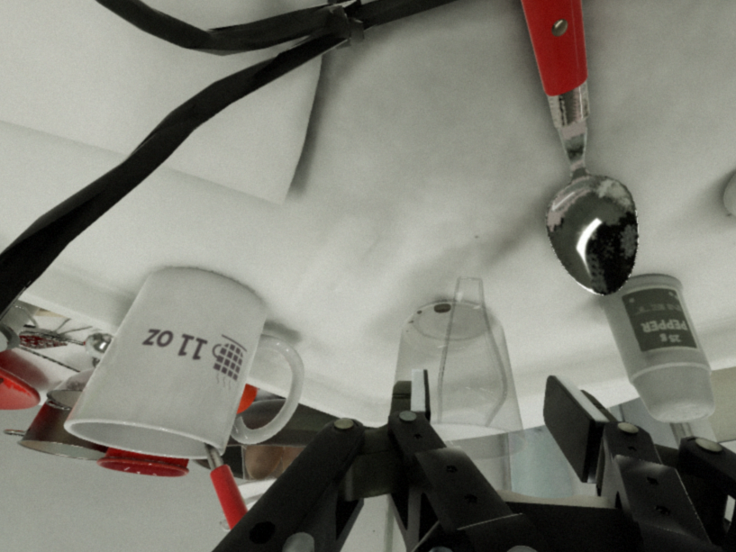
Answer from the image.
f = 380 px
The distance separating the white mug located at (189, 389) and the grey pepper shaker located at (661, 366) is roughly 0.243 m.
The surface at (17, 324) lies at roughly 0.284 m from the camera.
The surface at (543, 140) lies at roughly 0.149 m from the camera.
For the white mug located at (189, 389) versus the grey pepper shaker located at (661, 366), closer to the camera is the grey pepper shaker.
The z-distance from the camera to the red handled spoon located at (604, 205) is 0.167 m.
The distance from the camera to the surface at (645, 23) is 0.113 m.
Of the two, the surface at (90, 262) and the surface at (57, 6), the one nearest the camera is the surface at (57, 6).
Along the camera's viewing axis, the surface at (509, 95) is 0.137 m out.
